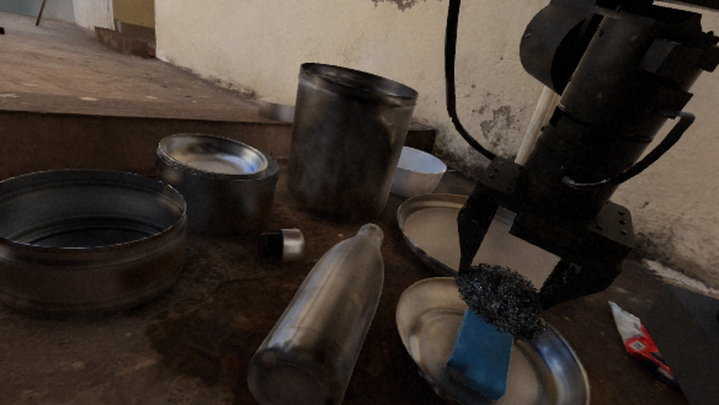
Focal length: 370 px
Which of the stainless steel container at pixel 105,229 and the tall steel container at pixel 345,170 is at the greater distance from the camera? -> the tall steel container
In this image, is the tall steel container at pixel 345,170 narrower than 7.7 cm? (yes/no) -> no
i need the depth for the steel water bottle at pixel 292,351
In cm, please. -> 22.4 cm
